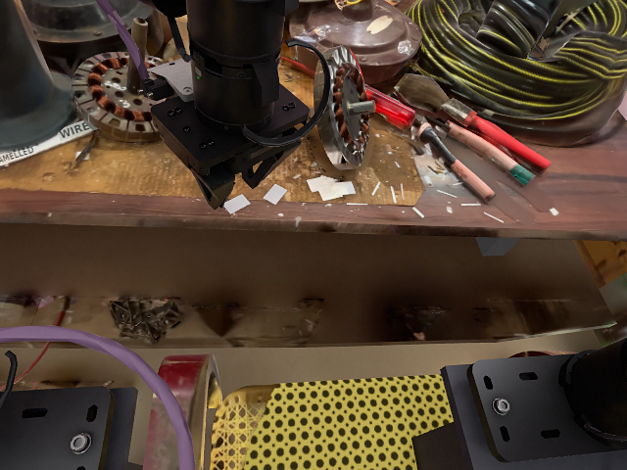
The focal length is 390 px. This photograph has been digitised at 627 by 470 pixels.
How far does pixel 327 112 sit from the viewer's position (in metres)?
0.393

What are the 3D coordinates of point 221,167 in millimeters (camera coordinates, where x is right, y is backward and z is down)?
(-68, -292, -50)

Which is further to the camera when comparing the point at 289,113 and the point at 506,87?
the point at 506,87

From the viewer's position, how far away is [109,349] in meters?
0.179

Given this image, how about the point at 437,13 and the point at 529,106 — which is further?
the point at 437,13

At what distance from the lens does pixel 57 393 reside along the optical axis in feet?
0.851

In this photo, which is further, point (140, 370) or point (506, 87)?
point (506, 87)

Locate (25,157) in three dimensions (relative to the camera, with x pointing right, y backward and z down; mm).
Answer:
(-309, -422, -84)

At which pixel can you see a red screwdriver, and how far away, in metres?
[397, 112], 0.506 metres

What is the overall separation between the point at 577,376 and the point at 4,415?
39.5 centimetres

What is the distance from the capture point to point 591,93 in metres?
0.508

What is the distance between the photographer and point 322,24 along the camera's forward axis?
0.530 meters

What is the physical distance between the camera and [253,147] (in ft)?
0.923

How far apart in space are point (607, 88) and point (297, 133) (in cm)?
46.9

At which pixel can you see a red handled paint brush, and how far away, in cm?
(414, 86), 53.1 cm

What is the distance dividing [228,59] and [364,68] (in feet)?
1.091

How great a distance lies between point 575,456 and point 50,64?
0.676 m

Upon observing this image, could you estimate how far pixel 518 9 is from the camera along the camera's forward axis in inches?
20.49

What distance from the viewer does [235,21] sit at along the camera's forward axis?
8.22 inches
